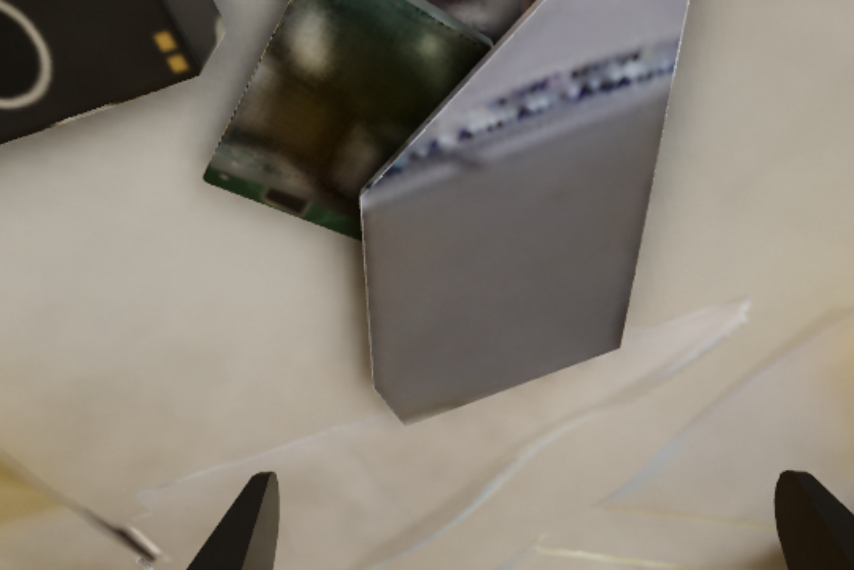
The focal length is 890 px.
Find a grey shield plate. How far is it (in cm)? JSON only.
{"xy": [563, 98], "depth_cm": 10.0}
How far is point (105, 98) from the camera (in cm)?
9.8
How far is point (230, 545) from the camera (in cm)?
7.3
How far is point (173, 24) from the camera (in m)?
0.092
